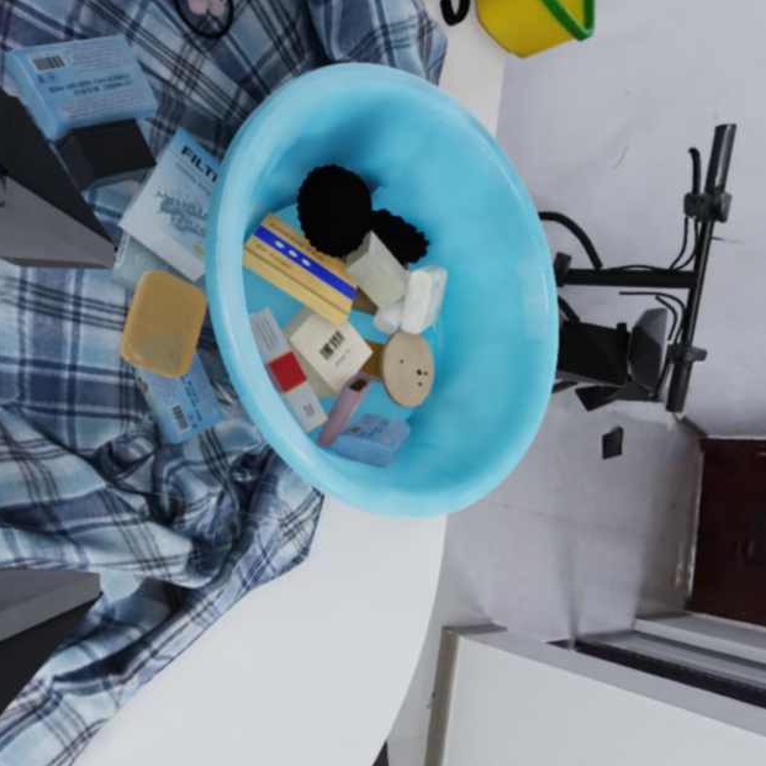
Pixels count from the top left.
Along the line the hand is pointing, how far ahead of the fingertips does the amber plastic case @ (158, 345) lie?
19 centimetres.
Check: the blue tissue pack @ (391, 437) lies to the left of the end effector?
No.
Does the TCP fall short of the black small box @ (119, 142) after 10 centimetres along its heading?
Yes.
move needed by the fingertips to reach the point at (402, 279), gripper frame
Right 7 centimetres, up 13 centimetres and forward 31 centimetres.
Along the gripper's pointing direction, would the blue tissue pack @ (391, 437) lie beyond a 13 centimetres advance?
Yes.
